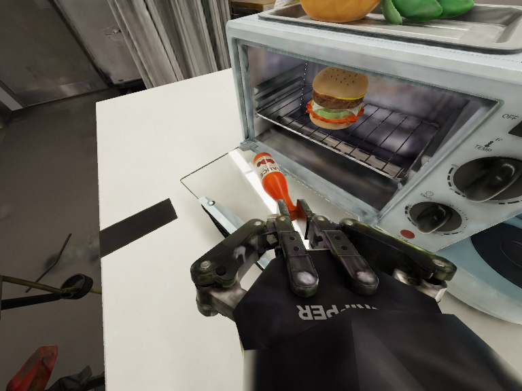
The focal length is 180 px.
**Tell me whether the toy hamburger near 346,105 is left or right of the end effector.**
right

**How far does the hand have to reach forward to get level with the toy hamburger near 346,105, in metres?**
0.08 m

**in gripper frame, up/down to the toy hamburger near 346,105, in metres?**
up: 0.10 m

